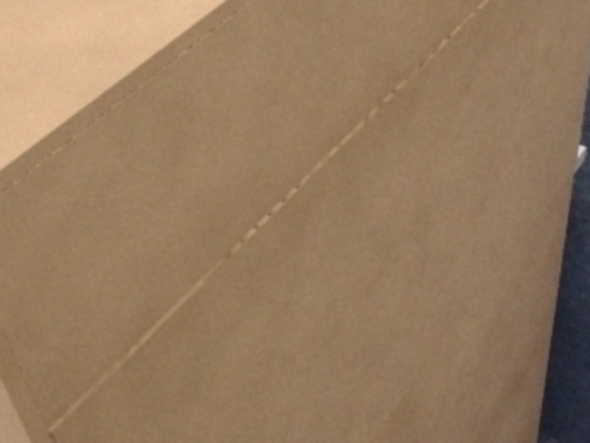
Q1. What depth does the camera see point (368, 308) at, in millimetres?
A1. About 642 mm

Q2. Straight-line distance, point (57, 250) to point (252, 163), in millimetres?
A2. About 126 mm

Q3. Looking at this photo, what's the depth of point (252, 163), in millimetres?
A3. About 461 mm

